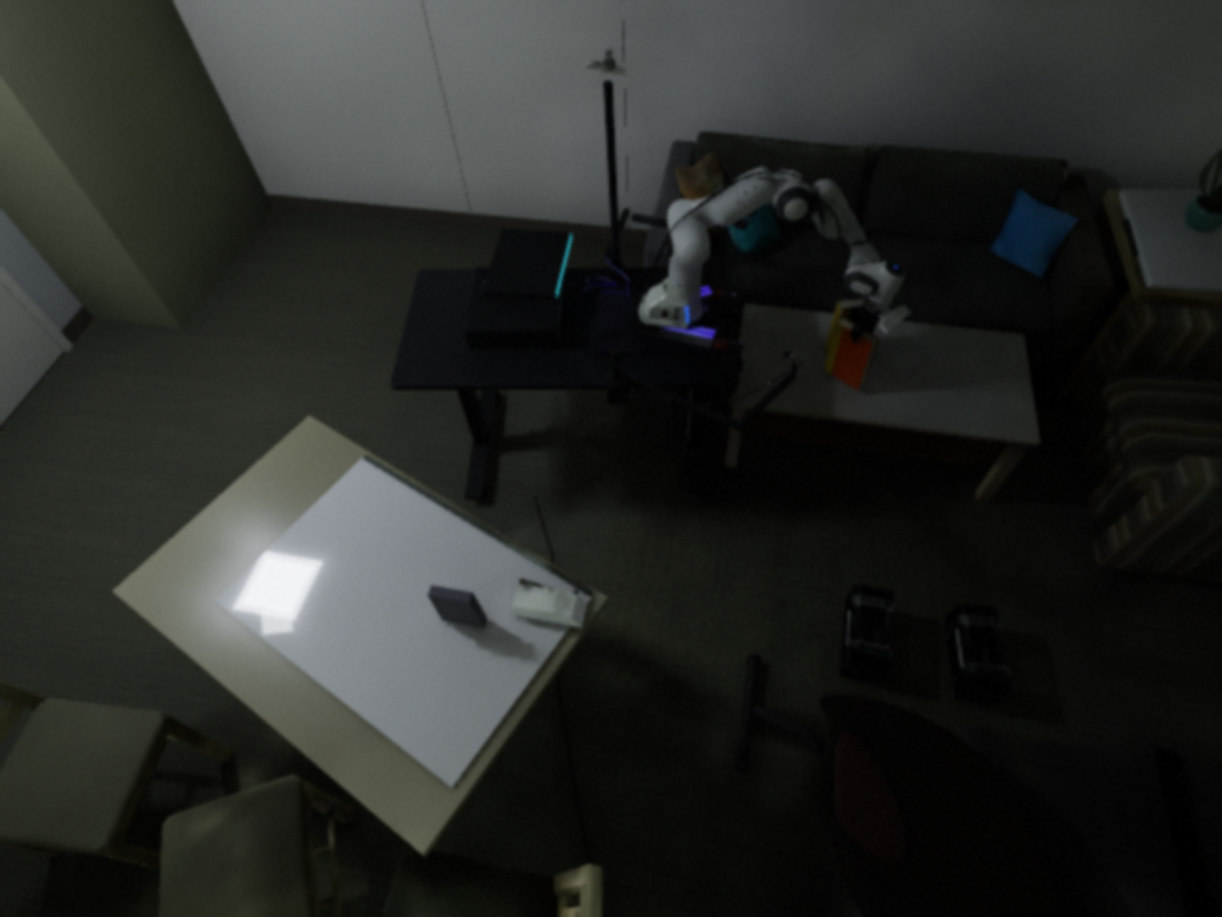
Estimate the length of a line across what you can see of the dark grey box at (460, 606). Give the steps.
Physical size ≈ 14.0 cm
Opposite edges: (431, 601), (484, 611)
Apparent size = √((484 − 431)² + (611 − 601)²) = 54 px
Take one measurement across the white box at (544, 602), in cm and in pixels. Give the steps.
Physical size ≈ 19.3 cm
Opposite edges: (515, 596), (585, 611)
Apparent size = √((585 − 515)² + (611 − 596)²) = 72 px
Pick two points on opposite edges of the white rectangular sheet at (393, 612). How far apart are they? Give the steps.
Physical size ≈ 59.5 cm
Opposite edges: (334, 693), (467, 515)
Apparent size = √((467 − 334)² + (693 − 515)²) = 222 px
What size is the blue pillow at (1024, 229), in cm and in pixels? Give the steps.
Physical size ≈ 24.2 cm
Opposite edges: (1006, 220), (1058, 248)
Apparent size = √((1058 − 1006)² + (248 − 220)²) = 59 px
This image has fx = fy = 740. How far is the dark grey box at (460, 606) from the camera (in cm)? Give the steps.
Distance = focal length × physical size / apparent size = 740 × 14.0 / 54 = 191.9 cm
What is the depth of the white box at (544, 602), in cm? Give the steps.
Distance = focal length × physical size / apparent size = 740 × 19.3 / 72 = 198.4 cm
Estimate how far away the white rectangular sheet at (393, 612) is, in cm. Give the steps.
Distance = focal length × physical size / apparent size = 740 × 59.5 / 222 = 198.3 cm
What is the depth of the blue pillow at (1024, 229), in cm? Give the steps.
Distance = focal length × physical size / apparent size = 740 × 24.2 / 59 = 303.5 cm
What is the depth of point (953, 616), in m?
2.639
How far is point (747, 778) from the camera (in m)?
2.467
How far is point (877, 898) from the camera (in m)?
2.112
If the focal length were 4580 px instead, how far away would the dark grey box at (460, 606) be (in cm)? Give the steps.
Distance = focal length × physical size / apparent size = 4580 × 14.0 / 54 = 1187.4 cm
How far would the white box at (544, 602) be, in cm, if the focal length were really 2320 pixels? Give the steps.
Distance = focal length × physical size / apparent size = 2320 × 19.3 / 72 = 621.9 cm
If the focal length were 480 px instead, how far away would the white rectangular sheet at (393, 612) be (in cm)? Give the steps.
Distance = focal length × physical size / apparent size = 480 × 59.5 / 222 = 128.6 cm
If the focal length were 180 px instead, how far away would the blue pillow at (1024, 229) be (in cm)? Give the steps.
Distance = focal length × physical size / apparent size = 180 × 24.2 / 59 = 73.8 cm
